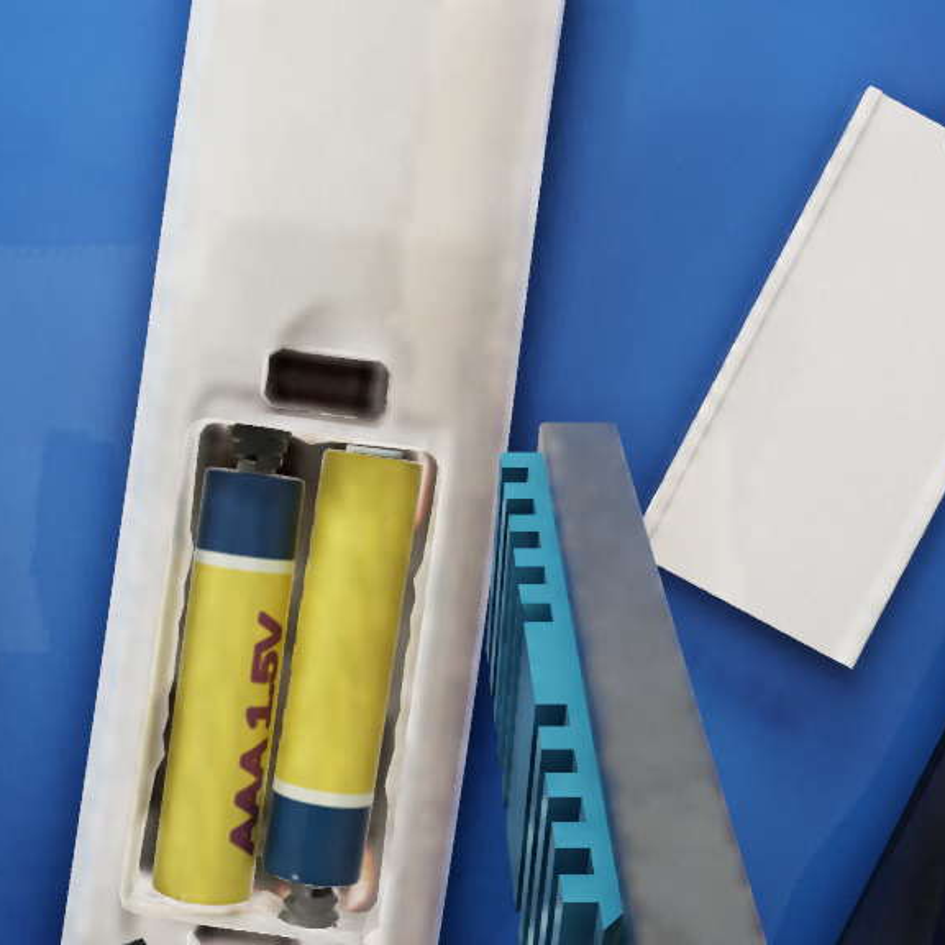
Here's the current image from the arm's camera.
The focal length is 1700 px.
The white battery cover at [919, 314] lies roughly 0.086 m from the fingertips.
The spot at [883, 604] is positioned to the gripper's right.
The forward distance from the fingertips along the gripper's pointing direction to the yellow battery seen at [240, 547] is 0.024 m.
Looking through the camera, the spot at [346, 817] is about 0.170 m away.
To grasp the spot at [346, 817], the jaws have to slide right.
